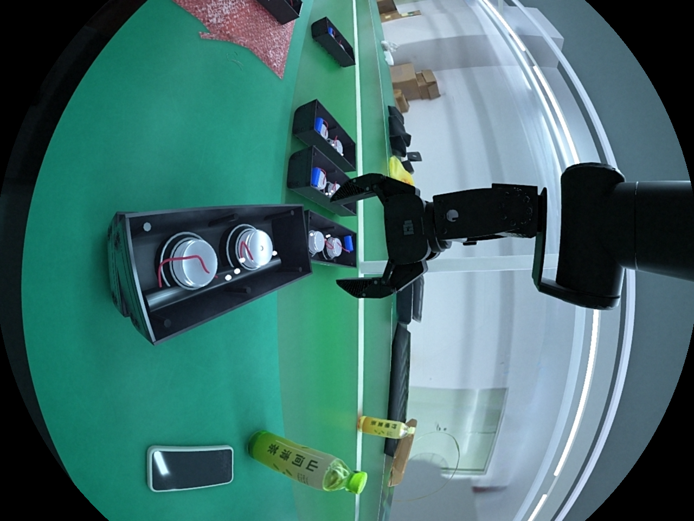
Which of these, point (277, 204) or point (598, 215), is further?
point (277, 204)

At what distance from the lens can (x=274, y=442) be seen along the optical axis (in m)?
0.304

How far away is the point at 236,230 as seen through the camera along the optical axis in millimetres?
256

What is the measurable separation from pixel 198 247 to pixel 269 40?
1.704ft

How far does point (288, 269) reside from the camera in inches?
12.19

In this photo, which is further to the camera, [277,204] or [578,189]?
[277,204]

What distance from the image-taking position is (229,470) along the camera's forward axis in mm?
250

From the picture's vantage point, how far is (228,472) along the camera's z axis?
24.8 centimetres

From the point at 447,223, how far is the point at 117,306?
1.048 ft

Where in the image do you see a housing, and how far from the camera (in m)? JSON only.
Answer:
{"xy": [243, 253], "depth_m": 0.244}

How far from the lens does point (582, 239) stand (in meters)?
0.134

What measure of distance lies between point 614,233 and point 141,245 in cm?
39.3

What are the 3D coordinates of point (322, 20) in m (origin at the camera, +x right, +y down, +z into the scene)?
(-0.078, -0.775, 0.512)

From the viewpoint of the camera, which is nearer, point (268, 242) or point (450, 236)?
point (450, 236)

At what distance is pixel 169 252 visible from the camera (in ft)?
0.580

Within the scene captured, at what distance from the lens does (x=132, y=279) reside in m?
0.121

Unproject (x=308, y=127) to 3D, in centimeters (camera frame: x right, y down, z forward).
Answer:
(-8.1, -28.1, 45.6)

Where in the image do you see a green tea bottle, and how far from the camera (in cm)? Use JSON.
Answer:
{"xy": [325, 468], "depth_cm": 25.4}

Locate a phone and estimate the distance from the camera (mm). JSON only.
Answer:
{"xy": [179, 473], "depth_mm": 177}

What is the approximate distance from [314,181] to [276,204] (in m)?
0.223
